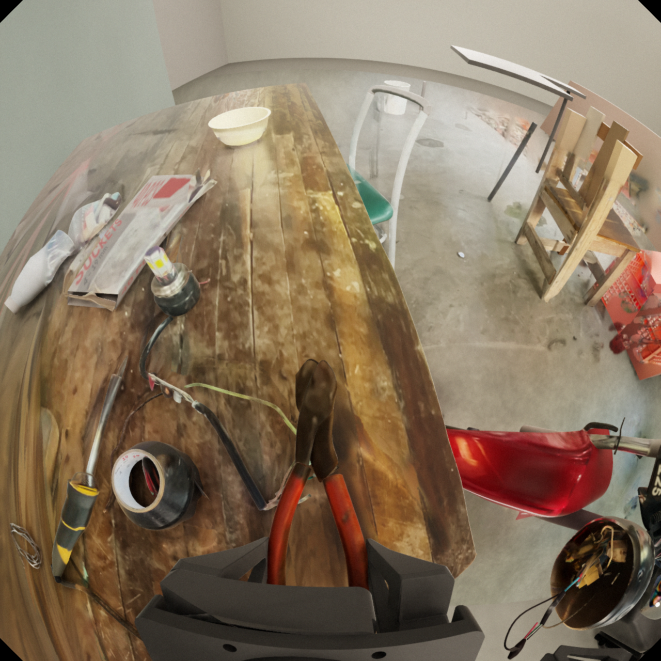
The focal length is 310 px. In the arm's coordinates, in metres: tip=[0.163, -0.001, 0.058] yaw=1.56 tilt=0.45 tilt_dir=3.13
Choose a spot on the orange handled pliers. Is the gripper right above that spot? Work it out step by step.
Orange handled pliers: at (311, 408)
Spot straight below the gripper: (321, 534)
Gap right in the picture ~ -0.004 m
Gap up in the picture ~ 0.086 m
Picture right, in the arm's axes = (cos(yaw), sin(yaw)) = (cos(1.56), sin(1.56)) = (0.011, 1.000)
Picture up, in the arm's axes = (-sin(yaw), cos(yaw)) = (-1.000, 0.011)
Move = gap right * picture right + gap up * picture up = -0.004 * (0.011, 1.000) + 0.086 * (-1.000, 0.011) = (-0.086, -0.003) m
New position = tip + move = (0.163, -0.001) + (-0.086, -0.003) = (0.077, -0.004) m
Distance to move = sqrt((-0.086)**2 + (-0.003)**2) = 0.086 m
Lined up (within 0.02 m)? 0.086 >= 0.02, so no
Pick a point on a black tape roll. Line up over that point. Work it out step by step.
Black tape roll: at (171, 470)
Spot straight below the gripper: (321, 534)
Gap right in the picture ~ -0.117 m
Gap up in the picture ~ 0.043 m
Picture right, in the arm's axes = (cos(yaw), sin(yaw)) = (cos(1.56), sin(1.56)) = (0.011, 1.000)
Picture up, in the arm's axes = (-sin(yaw), cos(yaw)) = (-1.000, 0.011)
Move = gap right * picture right + gap up * picture up = -0.117 * (0.011, 1.000) + 0.043 * (-1.000, 0.011) = (-0.044, -0.117) m
New position = tip + move = (0.163, -0.001) + (-0.044, -0.117) = (0.119, -0.118) m
Distance to move = sqrt((-0.044)**2 + (-0.117)**2) = 0.125 m
Lined up before the move (within 0.02 m)? 0.125 >= 0.02, so no
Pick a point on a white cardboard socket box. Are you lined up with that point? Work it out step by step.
White cardboard socket box: at (117, 253)
Spot straight below the gripper: (321, 534)
Gap right in the picture ~ -0.298 m
Gap up in the picture ~ 0.314 m
Picture right, in the arm's axes = (cos(yaw), sin(yaw)) = (cos(1.56), sin(1.56)) = (0.011, 1.000)
Picture up, in the arm's axes = (-sin(yaw), cos(yaw)) = (-1.000, 0.011)
Move = gap right * picture right + gap up * picture up = -0.298 * (0.011, 1.000) + 0.314 * (-1.000, 0.011) = (-0.317, -0.295) m
New position = tip + move = (0.163, -0.001) + (-0.317, -0.295) = (-0.154, -0.296) m
Distance to move = sqrt((-0.317)**2 + (-0.295)**2) = 0.433 m
Lined up (within 0.02 m)? 0.433 >= 0.02, so no
